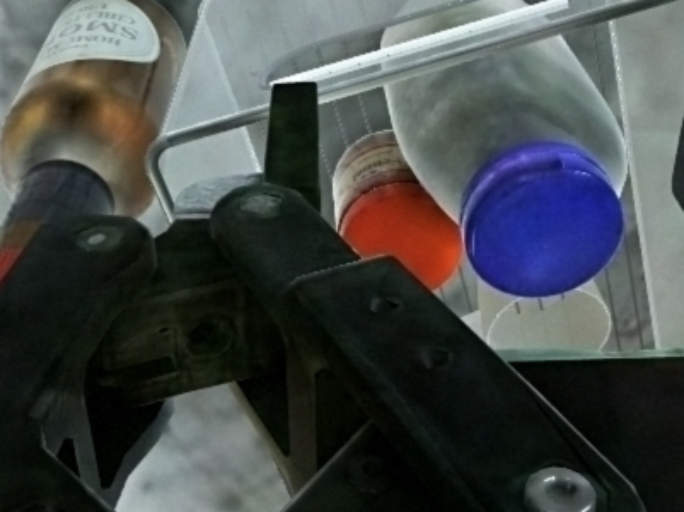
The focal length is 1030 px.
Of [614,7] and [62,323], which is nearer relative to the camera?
[62,323]

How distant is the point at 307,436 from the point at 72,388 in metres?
0.025

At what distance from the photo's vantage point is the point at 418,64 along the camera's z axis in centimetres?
25.2

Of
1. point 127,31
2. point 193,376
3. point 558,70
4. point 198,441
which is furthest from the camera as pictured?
point 198,441

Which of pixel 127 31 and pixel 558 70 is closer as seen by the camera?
pixel 558 70

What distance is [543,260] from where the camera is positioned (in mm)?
271

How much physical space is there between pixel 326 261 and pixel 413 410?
0.029 m

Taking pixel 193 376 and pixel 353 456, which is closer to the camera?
pixel 353 456

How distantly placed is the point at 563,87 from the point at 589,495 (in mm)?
234

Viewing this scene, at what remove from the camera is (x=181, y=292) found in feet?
0.381

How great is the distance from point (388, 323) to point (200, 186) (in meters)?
0.051

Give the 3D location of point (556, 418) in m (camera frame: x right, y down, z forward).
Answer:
(0.017, 0.013, 0.082)

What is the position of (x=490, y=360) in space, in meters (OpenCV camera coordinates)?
(0.013, 0.009, 0.088)

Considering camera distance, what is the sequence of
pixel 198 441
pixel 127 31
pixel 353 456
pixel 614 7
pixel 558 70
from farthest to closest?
pixel 198 441 > pixel 127 31 > pixel 558 70 > pixel 614 7 > pixel 353 456

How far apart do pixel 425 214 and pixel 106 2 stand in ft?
0.424

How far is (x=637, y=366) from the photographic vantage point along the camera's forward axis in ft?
0.324

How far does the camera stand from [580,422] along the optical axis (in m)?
0.092

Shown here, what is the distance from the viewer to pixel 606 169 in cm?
28.1

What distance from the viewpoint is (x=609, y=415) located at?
0.304ft

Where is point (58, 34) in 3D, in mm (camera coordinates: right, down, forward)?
(-91, -71, 327)

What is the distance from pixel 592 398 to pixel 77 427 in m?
0.050

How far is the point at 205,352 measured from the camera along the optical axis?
0.403 ft

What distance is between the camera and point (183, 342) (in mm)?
120
